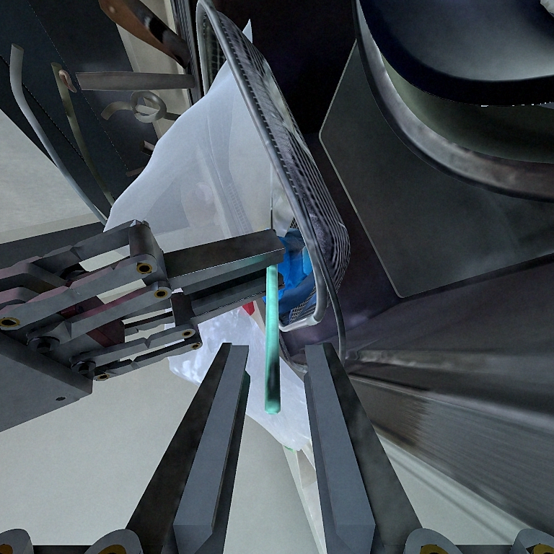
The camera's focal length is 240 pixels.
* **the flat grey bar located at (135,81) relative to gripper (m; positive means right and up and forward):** (-0.16, 0.20, 0.24)
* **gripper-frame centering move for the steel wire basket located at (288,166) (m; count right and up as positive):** (0.01, 0.09)
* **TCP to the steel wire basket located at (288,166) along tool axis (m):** 0.08
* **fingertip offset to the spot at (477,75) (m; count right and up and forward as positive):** (0.09, 0.12, 0.04)
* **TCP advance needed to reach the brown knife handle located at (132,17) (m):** 0.23
